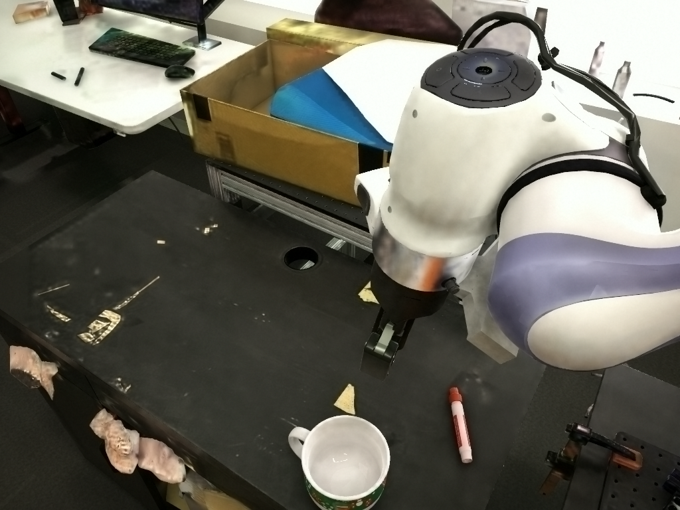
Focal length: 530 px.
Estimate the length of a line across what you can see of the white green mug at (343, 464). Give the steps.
Actual span: about 11.8 cm
Edge pixels: (304, 476), (389, 452)
Apparent span = sqrt((389 - 304)^2 + (476 - 452)^2) = 88 px
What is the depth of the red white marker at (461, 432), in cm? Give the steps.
Actual span: about 9.6 cm
Edge pixels: (455, 401), (467, 462)
Apparent span = sqrt((467 - 455)^2 + (462 - 401)^2) = 62 px
Distance from the camera = focal length * actual span / apparent span = 530 * 9.6 / 62 = 82.1 cm
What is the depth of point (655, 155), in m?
1.68
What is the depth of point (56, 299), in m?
1.04
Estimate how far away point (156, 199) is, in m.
1.28
